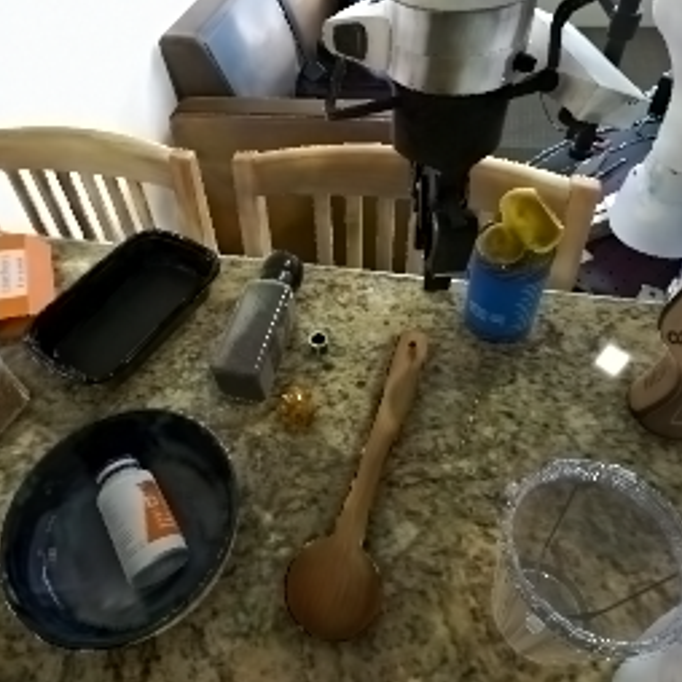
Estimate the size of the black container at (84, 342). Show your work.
Real size ≈ 22.4 cm
Opposite edges: (56, 372), (190, 239)
Size in pixels = √((190 - 56)² + (372 - 239)²) = 189 px
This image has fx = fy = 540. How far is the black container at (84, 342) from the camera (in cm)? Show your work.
Depth = focal length × real size / size in pixels = 540 × 22.4 / 189 = 64.0 cm
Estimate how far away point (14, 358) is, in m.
0.64
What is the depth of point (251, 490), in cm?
49.8
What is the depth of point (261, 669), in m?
0.41
